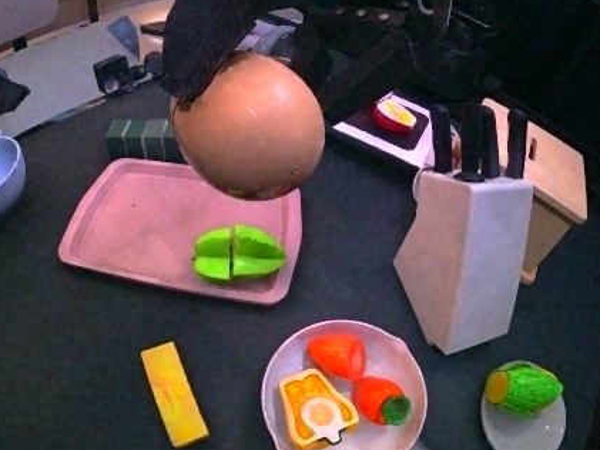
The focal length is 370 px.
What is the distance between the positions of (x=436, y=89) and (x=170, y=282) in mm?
525

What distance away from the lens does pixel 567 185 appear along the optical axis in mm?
303

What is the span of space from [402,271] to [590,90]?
0.61 metres

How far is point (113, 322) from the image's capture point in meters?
0.27

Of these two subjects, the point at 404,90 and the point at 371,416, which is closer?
the point at 371,416

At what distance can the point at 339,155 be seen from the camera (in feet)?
1.48

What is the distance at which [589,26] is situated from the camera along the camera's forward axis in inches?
18.61

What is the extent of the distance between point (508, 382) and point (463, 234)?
12.4 cm

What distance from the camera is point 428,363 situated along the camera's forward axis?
283 mm

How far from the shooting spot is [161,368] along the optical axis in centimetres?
24.0

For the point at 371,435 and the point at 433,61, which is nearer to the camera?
the point at 371,435

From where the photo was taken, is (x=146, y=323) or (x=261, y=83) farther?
(x=146, y=323)

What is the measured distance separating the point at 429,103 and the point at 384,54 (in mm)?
534

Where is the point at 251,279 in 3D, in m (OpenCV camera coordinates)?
(-0.042, 0.047, 0.313)

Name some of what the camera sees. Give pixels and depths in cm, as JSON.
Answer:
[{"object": "knife block", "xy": [455, 218], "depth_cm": 24.7}, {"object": "toy half apple", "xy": [388, 111], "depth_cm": 42.6}, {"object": "toy corn", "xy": [538, 382], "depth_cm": 22.7}, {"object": "green block", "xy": [134, 134], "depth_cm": 37.0}]

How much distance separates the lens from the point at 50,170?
368 millimetres

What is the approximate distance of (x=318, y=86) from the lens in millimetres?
151

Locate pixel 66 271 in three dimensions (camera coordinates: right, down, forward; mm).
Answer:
(-214, 43, 288)
